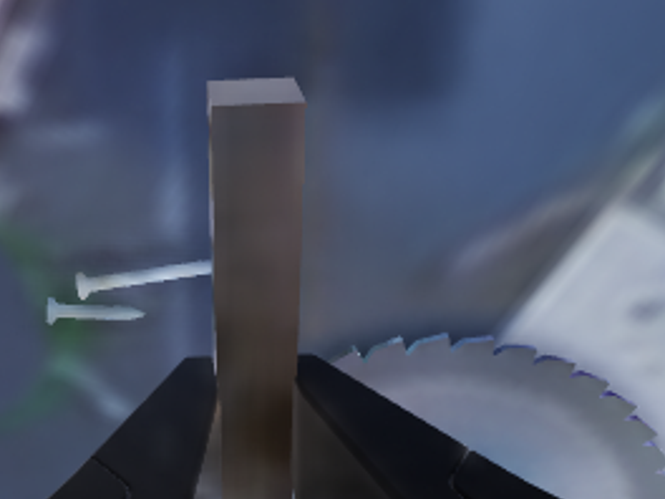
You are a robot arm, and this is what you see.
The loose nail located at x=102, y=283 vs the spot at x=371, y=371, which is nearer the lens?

The loose nail located at x=102, y=283, by the look of it.

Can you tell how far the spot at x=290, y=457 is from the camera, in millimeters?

I'd estimate 104 mm.

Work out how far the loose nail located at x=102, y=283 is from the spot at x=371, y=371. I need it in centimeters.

Just about 6.0 cm.

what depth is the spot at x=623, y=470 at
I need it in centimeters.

Depth: 19.7 cm.

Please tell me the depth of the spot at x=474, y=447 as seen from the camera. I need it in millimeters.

The camera is 187 mm from the spot at x=474, y=447.

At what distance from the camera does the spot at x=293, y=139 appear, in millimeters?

I'd estimate 83 mm.

